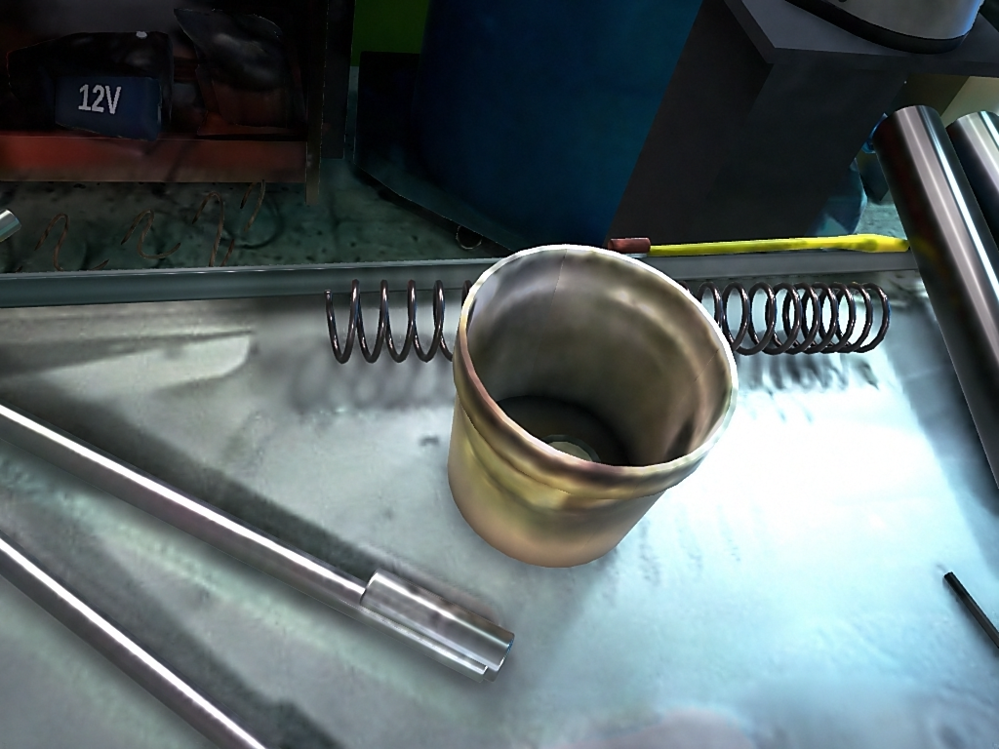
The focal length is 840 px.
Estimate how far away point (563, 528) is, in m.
0.279
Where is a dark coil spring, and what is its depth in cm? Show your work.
Position in the image: (797, 325)
Endpoints: (793, 285), (793, 354)
Span in pixels = 354 - 285 = 69 px
Physical span ~ 3.3 cm
Depth = focal length * physical span / span in pixels = 840 * 3.3 / 69 = 40.2 cm
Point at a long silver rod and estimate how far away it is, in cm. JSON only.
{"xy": [130, 485], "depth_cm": 28.2}
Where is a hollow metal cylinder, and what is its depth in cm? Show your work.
Position in the image: (631, 337)
Endpoints: (453, 499), (681, 285)
Span in pixels = sqrt((681 - 453)**2 + (499 - 285)**2) = 313 px
Physical span ~ 11.1 cm
Depth = focal length * physical span / span in pixels = 840 * 11.1 / 313 = 29.8 cm
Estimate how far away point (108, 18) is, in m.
1.459
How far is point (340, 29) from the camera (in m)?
1.357
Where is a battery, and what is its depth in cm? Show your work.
Position in the image: (130, 74)
Endpoints: (90, 32), (90, 131)
Span in pixels = 131 - 32 = 99 px
Physical span ~ 13.7 cm
Depth = focal length * physical span / span in pixels = 840 * 13.7 / 99 = 116.2 cm
